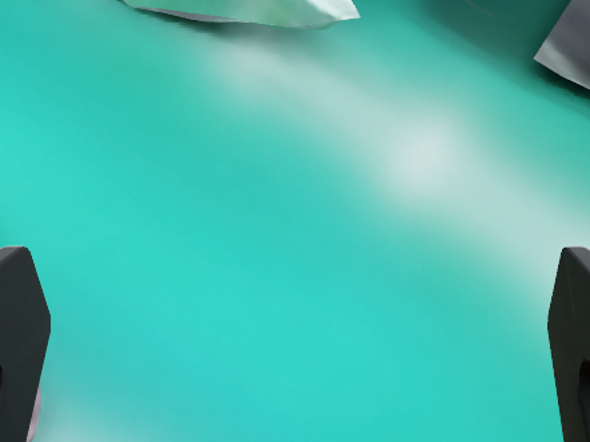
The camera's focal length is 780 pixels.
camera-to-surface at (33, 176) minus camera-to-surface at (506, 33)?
-4.0 inches

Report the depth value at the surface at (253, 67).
12.6 inches

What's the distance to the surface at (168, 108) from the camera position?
11.8 inches

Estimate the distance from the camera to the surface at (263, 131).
11.9 inches

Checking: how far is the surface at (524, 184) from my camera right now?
12.4 inches

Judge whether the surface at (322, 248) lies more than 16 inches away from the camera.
no

